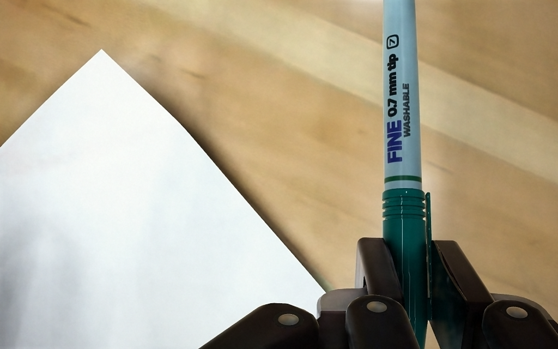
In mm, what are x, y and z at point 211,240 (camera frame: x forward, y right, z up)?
(249, -28, -28)

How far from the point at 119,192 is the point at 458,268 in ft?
0.518

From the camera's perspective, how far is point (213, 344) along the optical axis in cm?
10.5

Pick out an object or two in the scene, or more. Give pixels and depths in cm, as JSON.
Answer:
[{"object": "marker", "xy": [407, 159], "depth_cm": 16.4}]

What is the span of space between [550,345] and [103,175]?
0.196 m

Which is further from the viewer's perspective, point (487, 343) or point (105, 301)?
point (105, 301)

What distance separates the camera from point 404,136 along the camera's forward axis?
6.53 inches

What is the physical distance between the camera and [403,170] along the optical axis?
0.164 metres

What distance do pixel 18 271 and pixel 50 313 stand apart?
0.077 feet

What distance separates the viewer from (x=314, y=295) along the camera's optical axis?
24.7cm

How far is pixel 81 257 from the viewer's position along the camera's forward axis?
253mm

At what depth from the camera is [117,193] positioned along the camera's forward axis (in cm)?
25.3

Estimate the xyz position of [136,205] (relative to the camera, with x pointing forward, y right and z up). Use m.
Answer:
(0.252, -0.061, -0.013)

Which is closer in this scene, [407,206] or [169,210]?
[407,206]

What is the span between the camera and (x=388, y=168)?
0.166m

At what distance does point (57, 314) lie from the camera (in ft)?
0.832

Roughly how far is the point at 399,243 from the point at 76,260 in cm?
15.4

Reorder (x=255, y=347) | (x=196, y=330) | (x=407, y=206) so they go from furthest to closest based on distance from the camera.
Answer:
(x=196, y=330) → (x=407, y=206) → (x=255, y=347)
